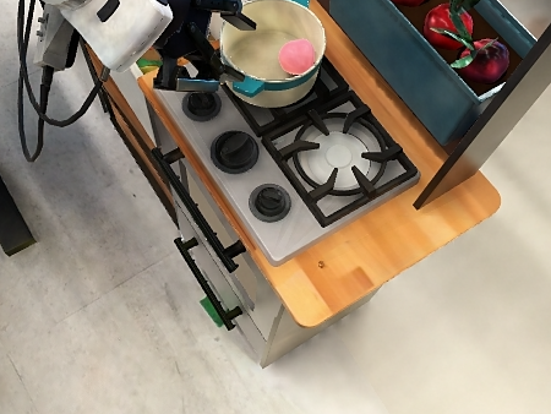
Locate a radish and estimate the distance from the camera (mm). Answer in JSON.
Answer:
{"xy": [484, 66], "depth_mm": 592}

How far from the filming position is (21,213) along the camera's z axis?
4.080 feet

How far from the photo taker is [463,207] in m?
0.706

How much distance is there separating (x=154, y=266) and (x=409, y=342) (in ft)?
1.865

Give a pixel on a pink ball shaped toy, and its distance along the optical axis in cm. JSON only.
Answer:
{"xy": [292, 55], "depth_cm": 69.4}

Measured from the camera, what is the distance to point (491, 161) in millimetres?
1417

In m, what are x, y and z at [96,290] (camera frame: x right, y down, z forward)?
(-0.385, 0.180, 1.202)

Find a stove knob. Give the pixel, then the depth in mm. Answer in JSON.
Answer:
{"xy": [198, 101], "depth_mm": 708}

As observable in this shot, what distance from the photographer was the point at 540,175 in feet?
4.626

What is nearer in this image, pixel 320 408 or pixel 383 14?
pixel 383 14

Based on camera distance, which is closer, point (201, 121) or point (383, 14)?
point (383, 14)

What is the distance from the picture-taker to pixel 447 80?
1.972ft

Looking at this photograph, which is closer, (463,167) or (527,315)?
(463,167)

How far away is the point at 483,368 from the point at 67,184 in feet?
3.265

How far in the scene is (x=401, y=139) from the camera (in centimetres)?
74.1

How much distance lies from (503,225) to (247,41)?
2.827 ft

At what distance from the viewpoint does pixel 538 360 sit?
1.217m

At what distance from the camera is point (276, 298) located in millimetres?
730

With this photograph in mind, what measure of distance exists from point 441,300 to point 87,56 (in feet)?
2.961

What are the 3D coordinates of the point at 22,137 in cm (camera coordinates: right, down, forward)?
(-27.9, -7.6, 62.2)
